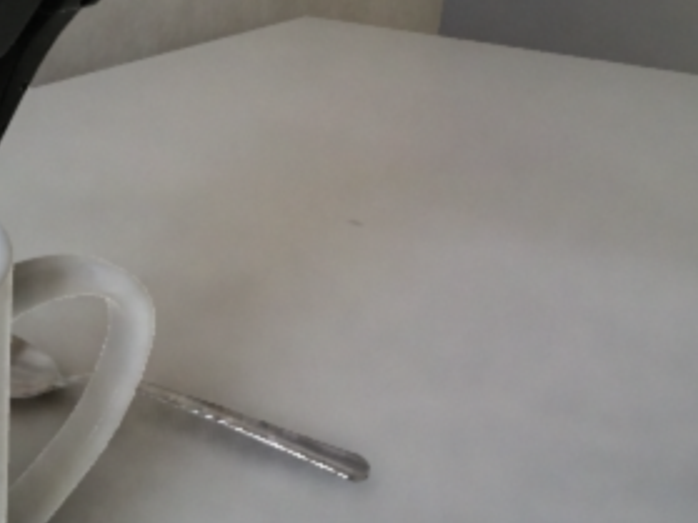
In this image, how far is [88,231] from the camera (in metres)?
0.386

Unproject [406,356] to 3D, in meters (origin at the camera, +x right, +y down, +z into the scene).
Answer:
(0.020, 0.033, 0.321)

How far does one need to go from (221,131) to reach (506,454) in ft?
1.166

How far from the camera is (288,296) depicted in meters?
0.353

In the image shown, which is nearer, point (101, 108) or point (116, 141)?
point (116, 141)

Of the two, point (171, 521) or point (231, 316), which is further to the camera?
point (231, 316)

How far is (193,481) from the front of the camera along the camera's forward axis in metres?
0.238

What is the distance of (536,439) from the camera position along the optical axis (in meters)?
0.283

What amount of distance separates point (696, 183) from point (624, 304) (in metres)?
0.243

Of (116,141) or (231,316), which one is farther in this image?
(116,141)

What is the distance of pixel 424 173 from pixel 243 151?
0.110 m

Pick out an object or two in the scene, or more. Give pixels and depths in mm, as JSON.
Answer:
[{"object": "silver spoon", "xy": [211, 411], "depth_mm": 254}]

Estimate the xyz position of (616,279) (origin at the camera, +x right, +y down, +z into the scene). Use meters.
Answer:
(0.121, 0.007, 0.419)

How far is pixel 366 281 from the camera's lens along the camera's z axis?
37.7cm

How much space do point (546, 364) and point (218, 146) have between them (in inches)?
10.95

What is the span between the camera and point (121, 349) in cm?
19.6

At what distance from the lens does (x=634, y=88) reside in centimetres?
92.9

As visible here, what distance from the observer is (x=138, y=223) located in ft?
1.321
